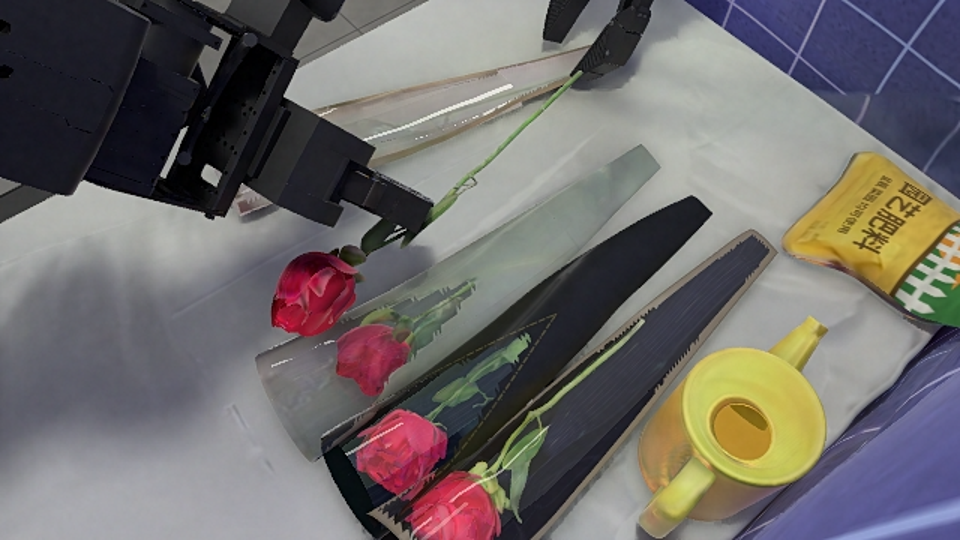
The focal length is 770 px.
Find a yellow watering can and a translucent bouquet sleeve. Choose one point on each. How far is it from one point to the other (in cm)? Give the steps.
Yellow watering can: at (764, 434), depth ≈ 59.4 cm
Translucent bouquet sleeve: at (341, 368), depth ≈ 57.1 cm
Difference in the image plane ≈ 32.8 cm
Depth difference = 59.4 - 57.1 = 2.3 cm
Total distance = √(difference in the image plane² + depth difference²) = √(32.8² + 2.3²) = 32.9 cm
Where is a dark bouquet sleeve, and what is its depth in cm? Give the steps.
Location: (521, 459)
Edges: (561, 375), (620, 445)
Apparent span = √((620 - 561)² + (445 - 375)²) = 92 px
True span ≈ 7.2 cm
Distance = focal length · true span / apparent span = 770 · 7.2 / 92 = 60.3 cm
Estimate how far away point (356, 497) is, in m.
0.56
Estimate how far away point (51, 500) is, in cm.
56.5
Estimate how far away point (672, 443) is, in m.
0.53
